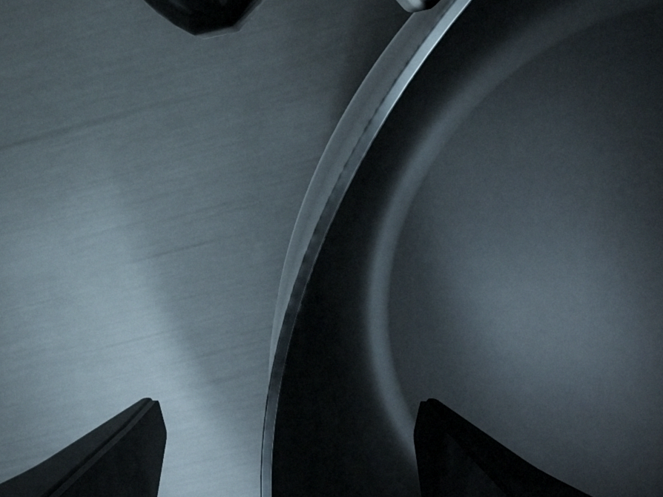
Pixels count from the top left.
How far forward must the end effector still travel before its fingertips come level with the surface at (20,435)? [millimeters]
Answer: Approx. 55 millimeters.
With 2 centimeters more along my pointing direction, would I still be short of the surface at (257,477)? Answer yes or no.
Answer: Yes
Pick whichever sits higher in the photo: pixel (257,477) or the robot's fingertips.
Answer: In the photo, the robot's fingertips appear higher than pixel (257,477).
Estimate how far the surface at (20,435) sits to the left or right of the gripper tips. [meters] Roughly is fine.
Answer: 0.09 meters to the left, more or less.
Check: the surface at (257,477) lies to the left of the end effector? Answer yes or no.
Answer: Yes
